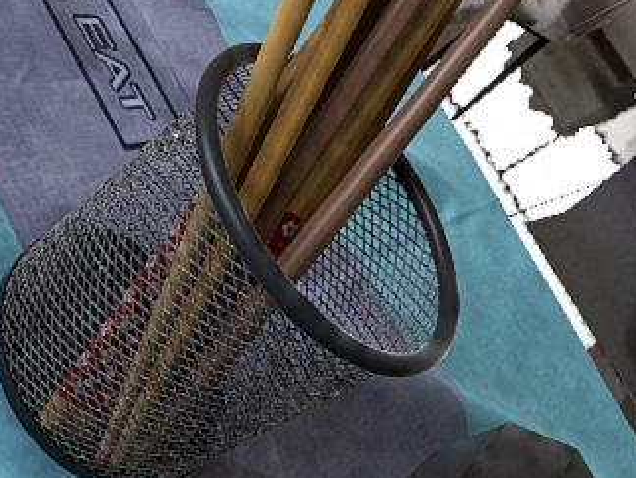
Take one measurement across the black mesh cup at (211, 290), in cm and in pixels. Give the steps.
Physical size: about 9.0 cm
Endpoints: (103, 183), (322, 400)
Size in the image = sqrt((322 - 103)^2 + (400 - 183)^2) = 308 px
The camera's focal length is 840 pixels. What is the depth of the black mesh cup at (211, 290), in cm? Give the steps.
Depth = focal length * physical size / size in the image = 840 * 9.0 / 308 = 24.5 cm
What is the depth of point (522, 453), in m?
0.150
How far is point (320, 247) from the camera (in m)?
0.229
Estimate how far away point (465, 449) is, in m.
0.157
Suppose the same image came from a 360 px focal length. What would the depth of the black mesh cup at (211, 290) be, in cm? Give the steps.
Depth = focal length * physical size / size in the image = 360 * 9.0 / 308 = 10.5 cm
